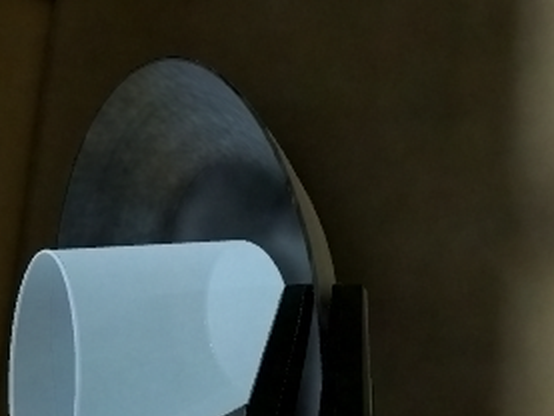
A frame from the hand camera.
Operator: Which of the point at <385, 75> and the point at <75, 75> is at the front, depth-wise?
Robot: The nearer one is the point at <385, 75>.
Operator: Looking at this photo, what's the depth of the point at <9, 113>?
Robot: Around 320 mm.
Operator: How far back from the lens is the point at <513, 225>?
Robot: I'd say 78 mm.
Operator: quick check: the point at <387, 153> or the point at <7, 123> closer to cam?
Robot: I'd say the point at <387, 153>.
Operator: How far off is the point at <523, 85> from whoever took this picture?
Robot: The point at <523, 85> sits about 74 mm away.
